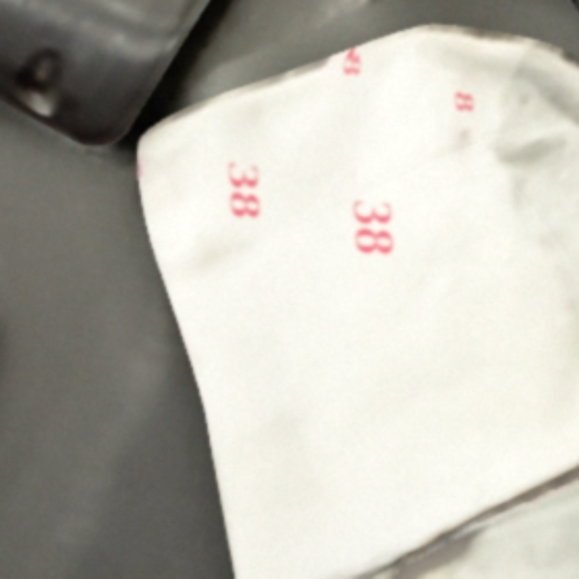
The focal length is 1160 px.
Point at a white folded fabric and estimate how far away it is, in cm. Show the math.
Position in the image: (563, 277)
Opposite edges: (395, 33), (513, 500)
Size in pixels = sqrt((513 - 395)^2 + (500 - 33)^2) = 482 px
Real size ≈ 10.7 cm
Distance from the camera = focal length * real size / size in pixels = 1160 * 10.7 / 482 = 25.8 cm
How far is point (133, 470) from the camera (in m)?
0.25
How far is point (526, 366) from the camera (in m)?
0.23
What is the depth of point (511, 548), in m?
0.23
